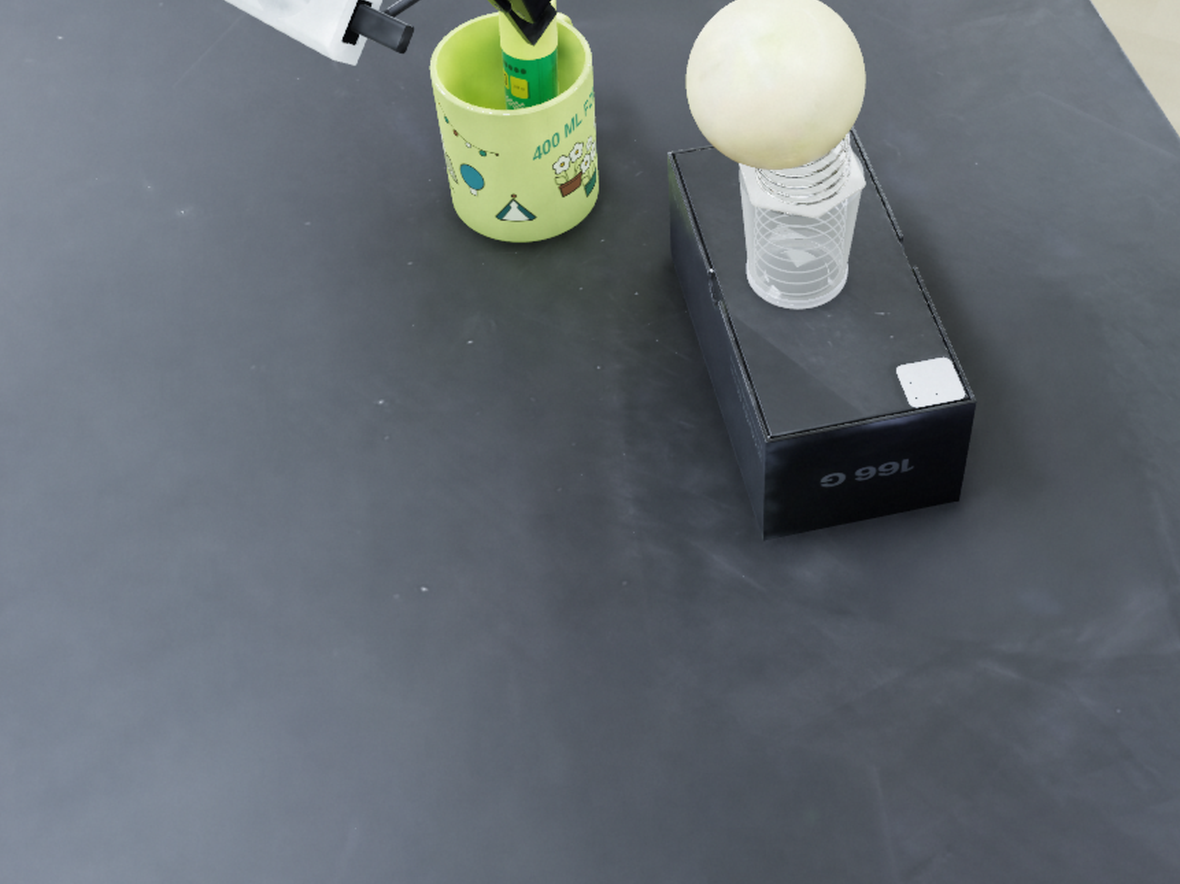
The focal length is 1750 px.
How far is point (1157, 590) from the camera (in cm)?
82.4
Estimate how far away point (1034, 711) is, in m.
0.784
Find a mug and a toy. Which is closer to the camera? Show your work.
Mug: pixel (554, 143), depth ≈ 92.9 cm
Toy: pixel (798, 73), depth ≈ 68.4 cm
Comparison: 68.4 < 92.9
Closer: toy
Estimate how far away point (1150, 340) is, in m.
0.923
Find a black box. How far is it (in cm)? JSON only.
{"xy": [799, 483], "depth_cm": 81.6}
